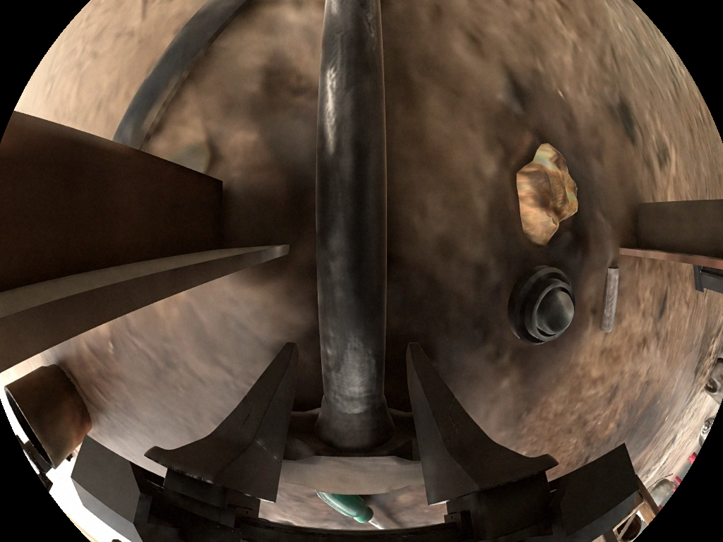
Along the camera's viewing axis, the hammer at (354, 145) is 3.2 inches out.
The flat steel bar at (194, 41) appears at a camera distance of 3.4 inches.
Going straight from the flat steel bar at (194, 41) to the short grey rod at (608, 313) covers 11.9 inches.
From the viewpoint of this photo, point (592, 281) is 4.7 inches away.
